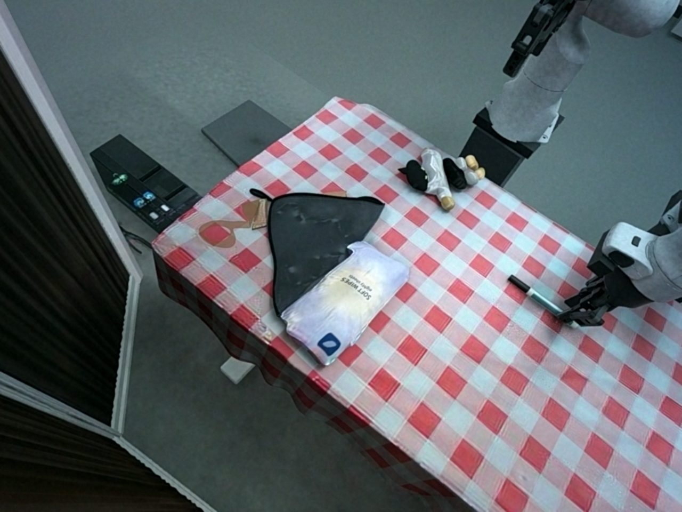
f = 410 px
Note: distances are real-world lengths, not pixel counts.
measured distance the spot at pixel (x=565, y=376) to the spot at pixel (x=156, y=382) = 1.09m.
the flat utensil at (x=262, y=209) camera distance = 0.79m.
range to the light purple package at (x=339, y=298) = 0.65m.
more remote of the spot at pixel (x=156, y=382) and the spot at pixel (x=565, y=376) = The spot at pixel (x=156, y=382).
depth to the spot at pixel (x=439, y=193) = 0.87m.
